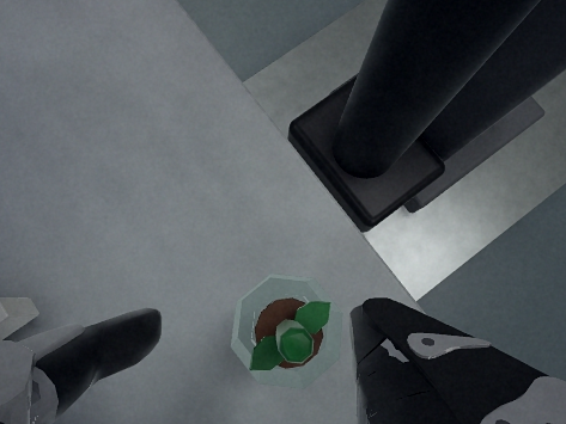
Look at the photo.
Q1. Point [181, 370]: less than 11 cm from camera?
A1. no

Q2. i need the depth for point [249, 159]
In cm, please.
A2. Maybe 24.1 cm.

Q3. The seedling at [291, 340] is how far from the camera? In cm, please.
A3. Looks like 12.3 cm.

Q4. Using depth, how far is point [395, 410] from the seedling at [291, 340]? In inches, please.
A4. approx 2.3 in

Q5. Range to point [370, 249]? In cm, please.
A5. I'd estimate 23.4 cm.

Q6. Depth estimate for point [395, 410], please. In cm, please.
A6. The depth is 6.7 cm.

